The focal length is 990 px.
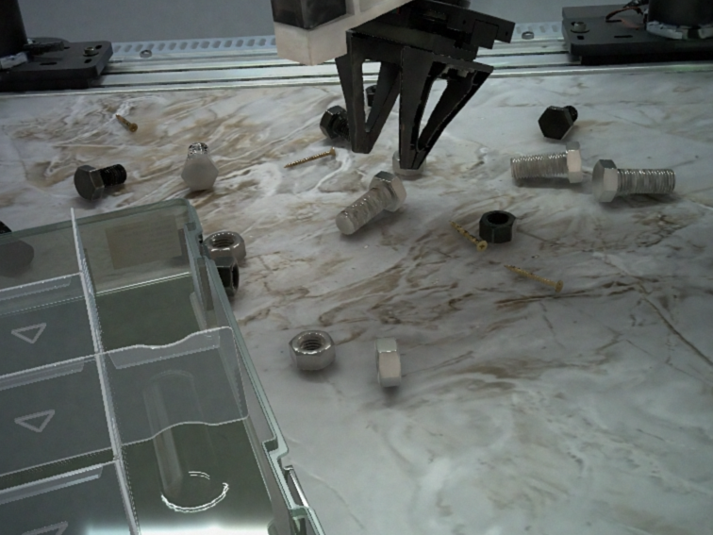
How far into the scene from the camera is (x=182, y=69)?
0.90 metres

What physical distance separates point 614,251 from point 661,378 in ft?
0.39

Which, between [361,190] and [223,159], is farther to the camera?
[223,159]

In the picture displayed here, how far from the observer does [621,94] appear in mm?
783

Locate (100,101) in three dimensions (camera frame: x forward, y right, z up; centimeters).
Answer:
(84.1, -21.8, 14.1)

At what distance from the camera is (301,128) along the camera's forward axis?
2.518 feet

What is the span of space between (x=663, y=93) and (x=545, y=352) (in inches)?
13.83

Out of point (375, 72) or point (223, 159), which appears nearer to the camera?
point (223, 159)

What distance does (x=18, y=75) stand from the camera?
866mm

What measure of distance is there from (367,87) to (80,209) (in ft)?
0.90

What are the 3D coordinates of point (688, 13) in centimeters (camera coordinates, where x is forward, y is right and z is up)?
(81.7, 27.3, 20.9)

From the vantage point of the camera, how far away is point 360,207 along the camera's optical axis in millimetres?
624

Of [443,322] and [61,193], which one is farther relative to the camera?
[61,193]

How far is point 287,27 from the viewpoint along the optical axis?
53.7cm

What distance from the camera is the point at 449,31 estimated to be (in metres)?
0.60

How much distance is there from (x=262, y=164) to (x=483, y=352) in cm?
27.0

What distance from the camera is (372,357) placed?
1.704 feet

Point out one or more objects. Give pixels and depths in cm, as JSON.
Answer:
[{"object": "black nut", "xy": [505, 225], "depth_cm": 60.0}, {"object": "silver nut", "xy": [324, 347], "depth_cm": 51.0}, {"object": "black screw", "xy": [561, 121], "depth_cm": 71.2}, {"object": "silver screw", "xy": [365, 209], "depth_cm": 62.4}]
